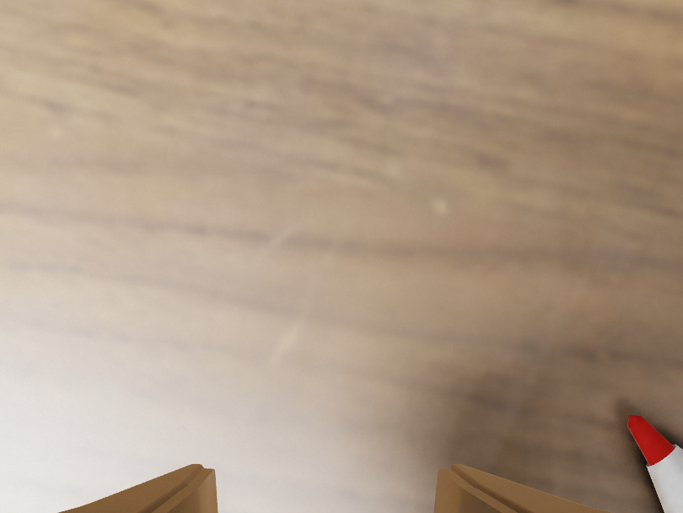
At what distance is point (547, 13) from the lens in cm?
18.4

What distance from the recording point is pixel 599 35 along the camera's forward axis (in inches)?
7.25

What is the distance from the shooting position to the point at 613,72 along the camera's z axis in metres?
0.184

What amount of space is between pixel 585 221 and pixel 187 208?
5.8 cm

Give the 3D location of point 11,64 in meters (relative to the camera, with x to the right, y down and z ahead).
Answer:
(-0.049, -0.028, 0.185)

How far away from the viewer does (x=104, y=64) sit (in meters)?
0.185

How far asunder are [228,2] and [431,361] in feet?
0.199

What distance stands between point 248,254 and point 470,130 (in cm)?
3.7

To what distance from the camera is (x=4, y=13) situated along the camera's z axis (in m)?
0.186

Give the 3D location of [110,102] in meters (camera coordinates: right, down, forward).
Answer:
(-0.034, -0.023, 0.185)

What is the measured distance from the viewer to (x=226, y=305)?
18.3 centimetres

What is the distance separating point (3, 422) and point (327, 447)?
4.8 cm

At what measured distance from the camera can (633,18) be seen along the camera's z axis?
0.604 feet

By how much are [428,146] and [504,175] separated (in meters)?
0.012

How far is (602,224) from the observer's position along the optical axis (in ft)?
0.599

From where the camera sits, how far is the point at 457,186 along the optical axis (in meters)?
0.183

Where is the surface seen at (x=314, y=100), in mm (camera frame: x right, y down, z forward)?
(-4, -23, 184)
